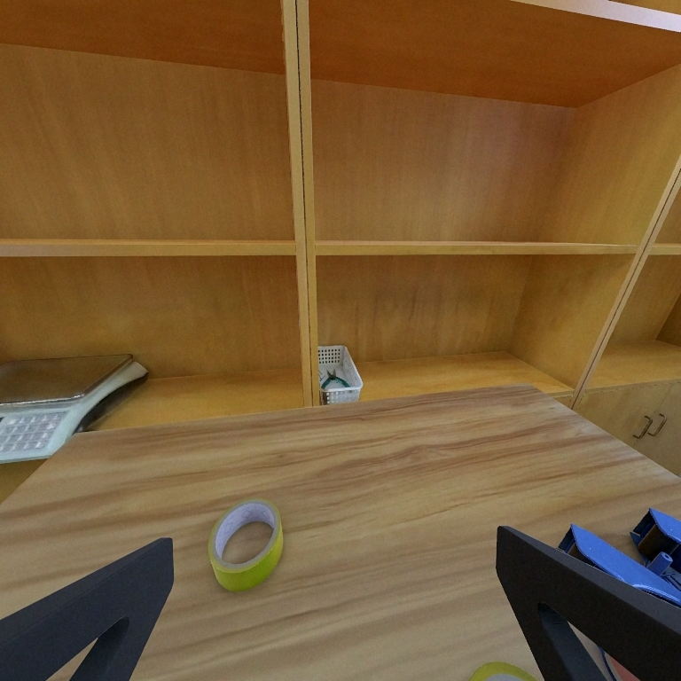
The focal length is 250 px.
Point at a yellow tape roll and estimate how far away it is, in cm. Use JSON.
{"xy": [265, 559], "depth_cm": 32.2}
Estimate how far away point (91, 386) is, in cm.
62.7
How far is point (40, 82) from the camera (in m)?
0.557
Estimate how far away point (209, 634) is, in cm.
28.8
